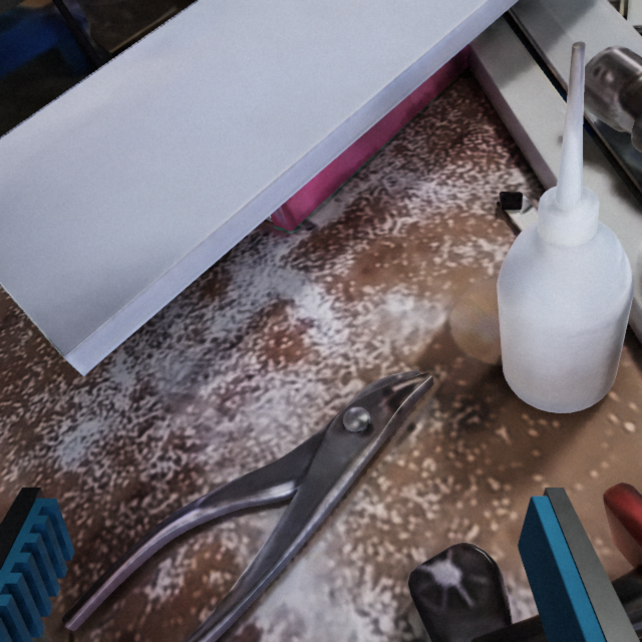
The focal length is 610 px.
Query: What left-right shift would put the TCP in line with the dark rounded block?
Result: right 59 millimeters
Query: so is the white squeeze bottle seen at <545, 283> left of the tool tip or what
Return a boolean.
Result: false
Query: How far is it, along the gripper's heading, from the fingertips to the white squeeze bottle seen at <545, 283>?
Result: 108 millimeters
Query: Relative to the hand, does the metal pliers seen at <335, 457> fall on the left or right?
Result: right
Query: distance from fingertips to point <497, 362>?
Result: 200 millimeters
